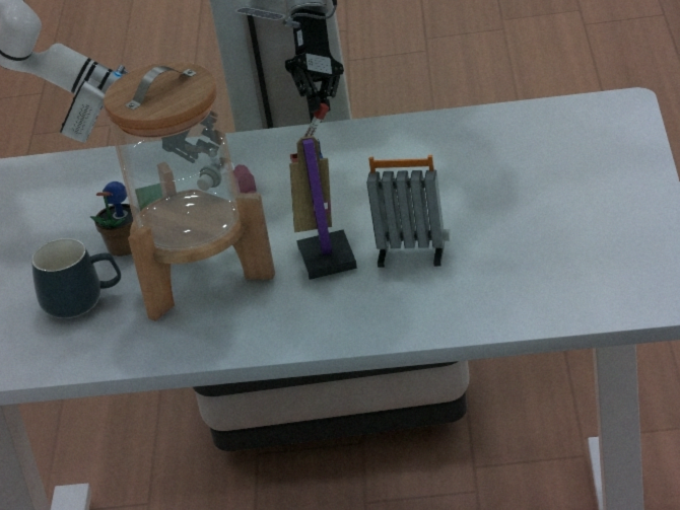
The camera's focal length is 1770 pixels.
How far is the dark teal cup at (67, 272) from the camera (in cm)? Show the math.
Real size ≈ 11.3 cm
Edge pixels: (41, 245), (97, 303)
Size in the image = √((97 − 41)² + (303 − 245)²) = 81 px
Distance = focal length × real size ÷ size in the image = 1770 × 11.3 ÷ 81 = 246.9 cm
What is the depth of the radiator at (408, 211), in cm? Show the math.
Real size ≈ 9.9 cm
Edge pixels: (371, 216), (441, 207)
Size in the image = √((441 − 371)² + (216 − 207)²) = 71 px
Distance = focal length × real size ÷ size in the image = 1770 × 9.9 ÷ 71 = 246.8 cm
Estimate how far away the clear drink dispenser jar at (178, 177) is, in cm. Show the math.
Real size ≈ 15.0 cm
Edge pixels: (125, 190), (233, 165)
Size in the image = √((233 − 125)² + (190 − 165)²) = 111 px
Distance = focal length × real size ÷ size in the image = 1770 × 15.0 ÷ 111 = 239.2 cm
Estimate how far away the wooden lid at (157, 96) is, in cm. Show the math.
Real size ≈ 15.1 cm
Edge pixels: (105, 109), (216, 82)
Size in the image = √((216 − 105)² + (109 − 82)²) = 114 px
Distance = focal length × real size ÷ size in the image = 1770 × 15.1 ÷ 114 = 234.4 cm
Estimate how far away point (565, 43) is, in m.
4.391
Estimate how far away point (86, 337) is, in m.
2.460
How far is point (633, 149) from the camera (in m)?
2.638
